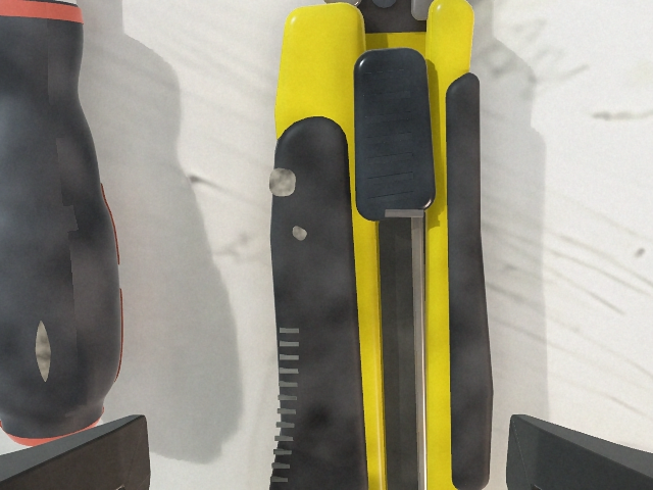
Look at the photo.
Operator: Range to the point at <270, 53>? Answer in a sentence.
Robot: From the viewpoint of this photo, the point at <270, 53> is 134mm away.
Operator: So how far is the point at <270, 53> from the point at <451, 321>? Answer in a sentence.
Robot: In the real scene, the point at <270, 53> and the point at <451, 321> are separated by 63mm, point to point.
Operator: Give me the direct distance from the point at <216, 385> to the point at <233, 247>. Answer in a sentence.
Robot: The distance separating the point at <216, 385> and the point at <233, 247> is roughly 34mm.
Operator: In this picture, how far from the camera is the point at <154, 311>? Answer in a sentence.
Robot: The camera depth at the point at <154, 311> is 150mm.
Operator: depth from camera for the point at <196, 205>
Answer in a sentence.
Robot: Relative to the camera, the point at <196, 205> sits at a depth of 143mm.
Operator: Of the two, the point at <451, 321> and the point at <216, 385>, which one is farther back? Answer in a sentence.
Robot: Between the point at <216, 385> and the point at <451, 321>, the one that lies farther from the camera is the point at <216, 385>.
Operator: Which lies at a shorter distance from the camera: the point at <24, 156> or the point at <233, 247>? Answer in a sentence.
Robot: In the depth comparison of the point at <24, 156> and the point at <233, 247>, the closer one is the point at <24, 156>.
